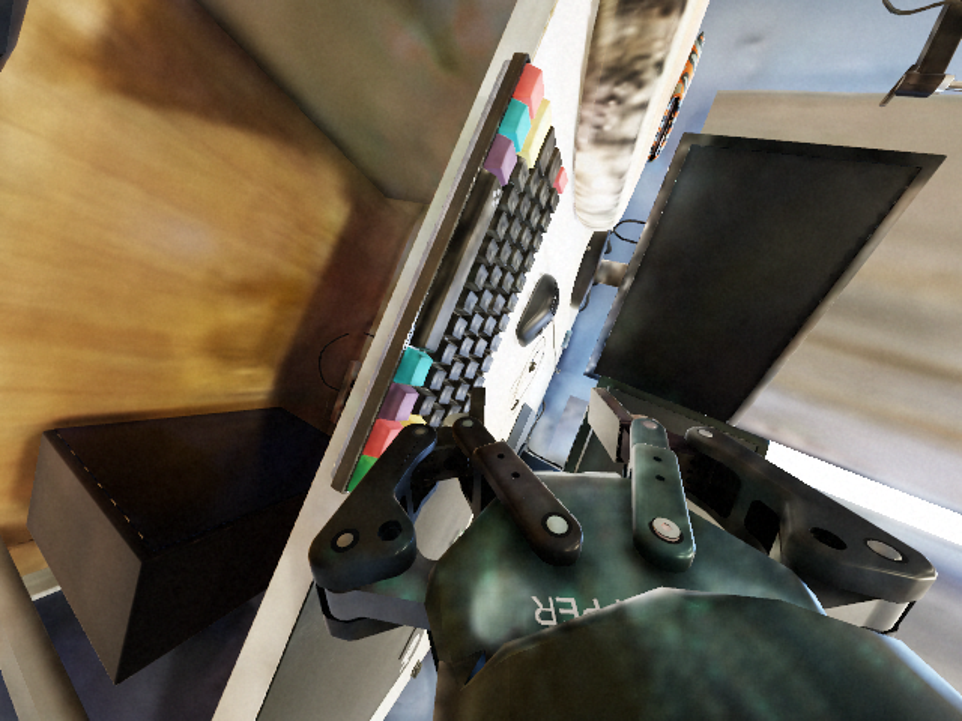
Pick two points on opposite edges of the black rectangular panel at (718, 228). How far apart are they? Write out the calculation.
True size ≈ 38.3 cm
Opposite edges: (661, 183), (825, 312)
Size in the image = √((825 - 661)² + (312 - 183)²) = 209 px
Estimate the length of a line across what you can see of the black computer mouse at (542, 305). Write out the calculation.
True size ≈ 10.9 cm
Opposite edges: (523, 347), (555, 278)
Size in the image = √((555 - 523)² + (347 - 278)²) = 76 px
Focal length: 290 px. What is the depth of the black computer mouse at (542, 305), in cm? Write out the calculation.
Distance from the camera = focal length · true size / size in the image = 290 · 10.9 / 76 = 41.6 cm
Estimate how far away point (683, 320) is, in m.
0.65
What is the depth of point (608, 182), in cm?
36.6
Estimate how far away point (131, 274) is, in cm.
57.2
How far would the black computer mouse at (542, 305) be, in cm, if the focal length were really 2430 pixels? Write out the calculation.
Distance from the camera = focal length · true size / size in the image = 2430 · 10.9 / 76 = 348.5 cm
